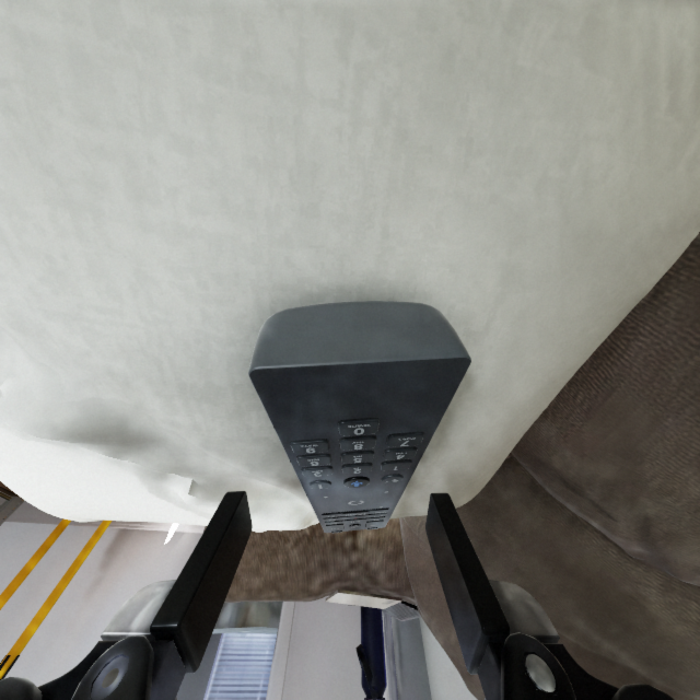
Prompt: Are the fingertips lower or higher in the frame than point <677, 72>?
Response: Lower.

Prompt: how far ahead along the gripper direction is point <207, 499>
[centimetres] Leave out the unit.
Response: 1.0

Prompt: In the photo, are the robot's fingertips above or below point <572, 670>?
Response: Above.

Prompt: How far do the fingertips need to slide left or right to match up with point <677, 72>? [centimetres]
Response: 9.3 to the right

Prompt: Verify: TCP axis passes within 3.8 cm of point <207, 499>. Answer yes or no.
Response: No.

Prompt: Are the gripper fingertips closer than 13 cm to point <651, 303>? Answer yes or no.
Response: No.

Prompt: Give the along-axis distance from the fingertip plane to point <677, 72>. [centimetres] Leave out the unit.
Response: 0.7

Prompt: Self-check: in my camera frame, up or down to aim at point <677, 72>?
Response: up

